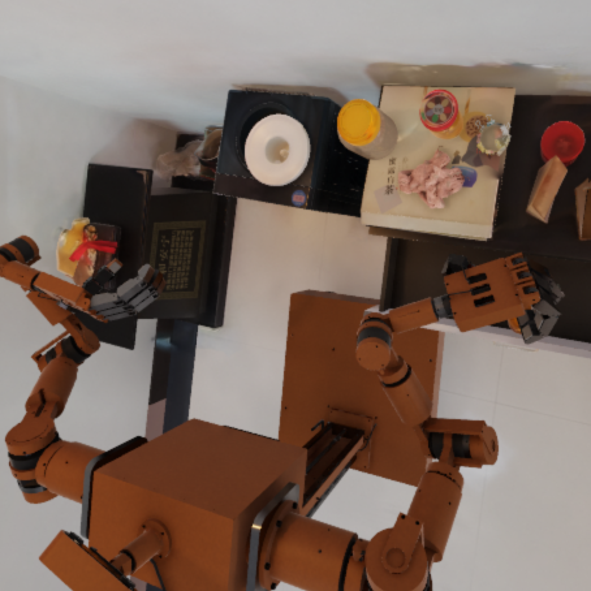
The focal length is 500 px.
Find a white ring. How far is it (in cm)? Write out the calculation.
Pixel: (277, 138)
Opposite edges: (277, 114), (277, 185)
Apparent span = 185 - 114 = 71 px
True span ~ 17.6 cm
Depth = focal length * true span / apparent span = 500 * 17.6 / 71 = 123.9 cm
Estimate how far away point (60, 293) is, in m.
1.156
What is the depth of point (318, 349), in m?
1.910
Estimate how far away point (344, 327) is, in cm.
187.1
